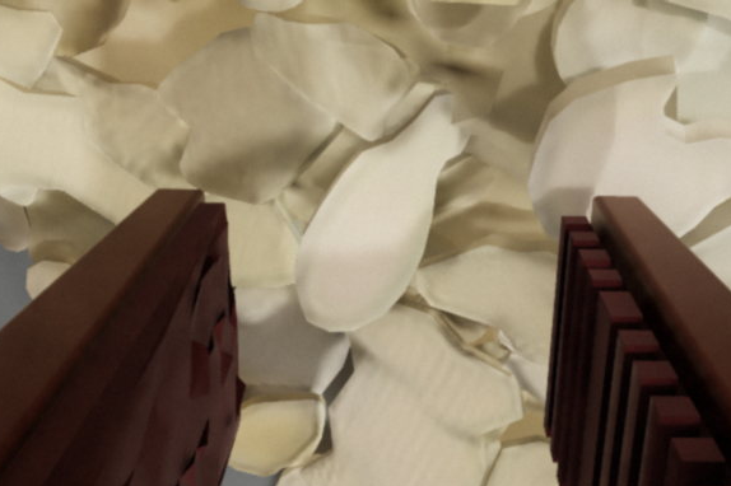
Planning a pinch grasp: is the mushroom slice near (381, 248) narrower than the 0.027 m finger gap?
Yes.
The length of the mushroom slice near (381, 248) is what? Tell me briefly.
Roughly 0.034 m.
